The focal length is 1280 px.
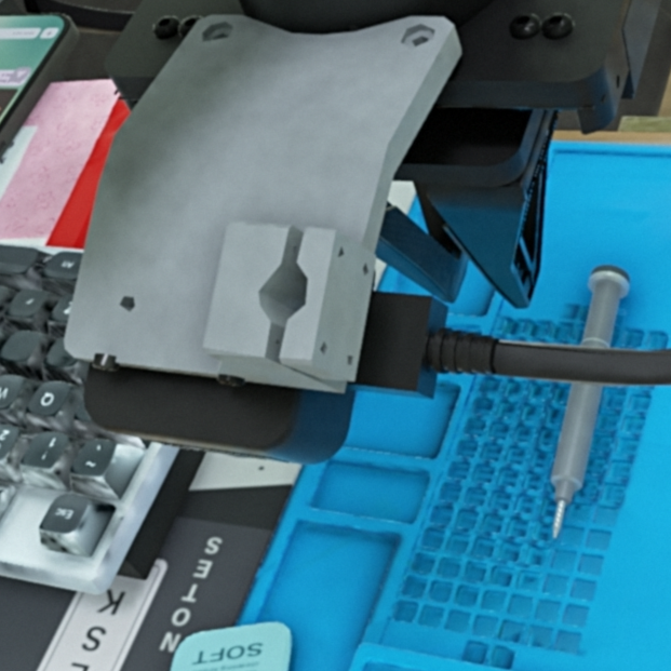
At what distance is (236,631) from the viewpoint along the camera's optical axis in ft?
1.300

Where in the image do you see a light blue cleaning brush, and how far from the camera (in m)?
[206, 666], 0.392 m

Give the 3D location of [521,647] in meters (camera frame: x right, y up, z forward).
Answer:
(0.054, -0.091, 0.372)

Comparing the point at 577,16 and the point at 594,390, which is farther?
the point at 594,390

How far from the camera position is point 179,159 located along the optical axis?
0.729 ft

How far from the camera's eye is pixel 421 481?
421 millimetres

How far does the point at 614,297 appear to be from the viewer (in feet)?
1.397

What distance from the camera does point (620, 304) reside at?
1.426 feet

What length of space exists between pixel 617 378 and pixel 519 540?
0.672 ft

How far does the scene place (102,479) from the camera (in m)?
0.403

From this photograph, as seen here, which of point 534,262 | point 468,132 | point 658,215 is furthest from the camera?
point 658,215

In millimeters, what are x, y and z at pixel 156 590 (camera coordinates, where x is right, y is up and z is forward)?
(-58, -83, 429)

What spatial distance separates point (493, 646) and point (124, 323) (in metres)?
0.198

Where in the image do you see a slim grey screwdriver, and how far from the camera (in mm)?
(584,413), 402 mm

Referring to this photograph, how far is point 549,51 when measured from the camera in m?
0.221

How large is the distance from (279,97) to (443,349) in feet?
0.173

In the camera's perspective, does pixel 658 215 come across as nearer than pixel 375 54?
No

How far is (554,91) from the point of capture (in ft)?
0.715

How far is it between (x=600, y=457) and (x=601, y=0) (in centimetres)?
20.5
